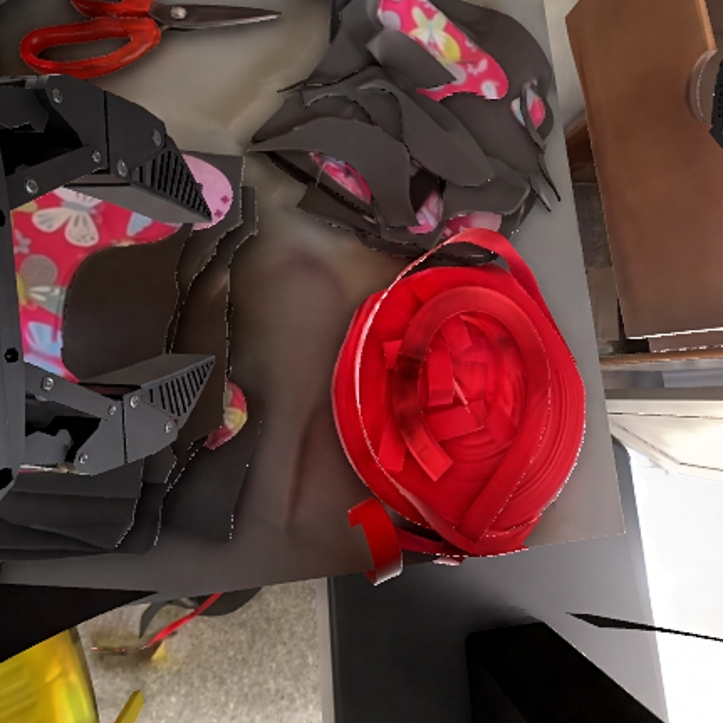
Which is further off, point (79,552) or point (401,61)?
Answer:
point (401,61)
Check: the grey-bordered pink sheet at (203,237) nearer than 40cm to camera? Write 1 for yes and 0 for no.
Answer:
1
Depth of point (478,220) from the viewer in cm?
Answer:
32.0
Are the camera and the curved grey offcut at (379,151) separated by more than 20cm? Write 1 for yes and 0 for no.
Answer:
1
Let me know the depth of the red ribbon at (472,376). Measure in cm.
Answer:
31.0
